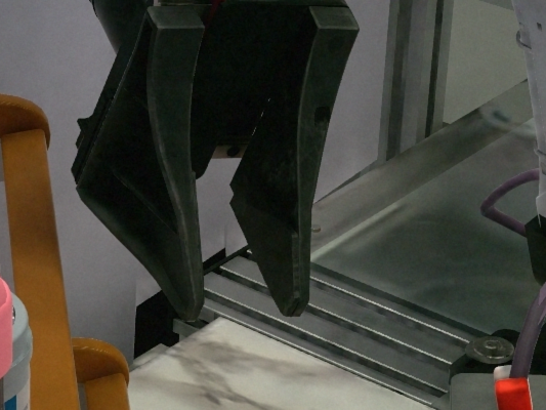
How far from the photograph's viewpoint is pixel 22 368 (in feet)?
2.816

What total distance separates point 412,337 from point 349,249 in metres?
0.113

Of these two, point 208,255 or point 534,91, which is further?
point 208,255

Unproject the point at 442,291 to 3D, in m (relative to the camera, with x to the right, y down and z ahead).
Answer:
(0.113, 0.058, 1.627)

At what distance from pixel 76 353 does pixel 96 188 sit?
0.696 feet

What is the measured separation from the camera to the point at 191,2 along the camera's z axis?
97.2cm

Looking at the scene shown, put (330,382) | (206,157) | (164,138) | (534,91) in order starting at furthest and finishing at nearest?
(330,382)
(534,91)
(206,157)
(164,138)

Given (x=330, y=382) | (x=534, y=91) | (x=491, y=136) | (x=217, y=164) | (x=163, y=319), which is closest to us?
(x=534, y=91)

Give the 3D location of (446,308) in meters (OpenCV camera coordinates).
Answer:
(0.114, 0.068, 1.608)

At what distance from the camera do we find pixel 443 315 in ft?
5.248

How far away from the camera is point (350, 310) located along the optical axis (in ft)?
5.275

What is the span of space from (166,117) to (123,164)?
43 millimetres

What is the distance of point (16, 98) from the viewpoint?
1.145 metres

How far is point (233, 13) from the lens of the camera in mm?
972

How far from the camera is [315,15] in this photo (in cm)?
98.3

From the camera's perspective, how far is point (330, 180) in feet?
5.838

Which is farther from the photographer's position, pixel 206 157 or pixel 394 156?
pixel 394 156

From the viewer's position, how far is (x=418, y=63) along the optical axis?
1.805m

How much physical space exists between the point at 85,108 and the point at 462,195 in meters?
0.374

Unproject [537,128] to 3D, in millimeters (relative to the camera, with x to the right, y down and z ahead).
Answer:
(146, -42, 1347)

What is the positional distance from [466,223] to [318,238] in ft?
0.356

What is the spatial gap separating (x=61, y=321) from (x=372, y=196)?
771mm

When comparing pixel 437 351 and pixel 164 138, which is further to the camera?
pixel 437 351
